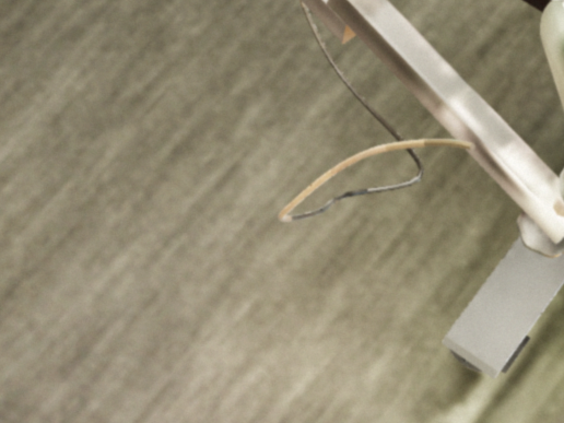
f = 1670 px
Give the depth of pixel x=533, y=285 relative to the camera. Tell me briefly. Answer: 1.93 metres.
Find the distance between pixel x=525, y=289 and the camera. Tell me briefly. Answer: About 1.93 metres.
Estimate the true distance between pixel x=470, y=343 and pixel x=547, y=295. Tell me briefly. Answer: ~0.11 metres
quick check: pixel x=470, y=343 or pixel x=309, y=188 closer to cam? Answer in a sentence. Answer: Pixel x=309, y=188 is nearer the lens.
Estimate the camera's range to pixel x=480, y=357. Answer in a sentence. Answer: The depth is 1.89 metres.
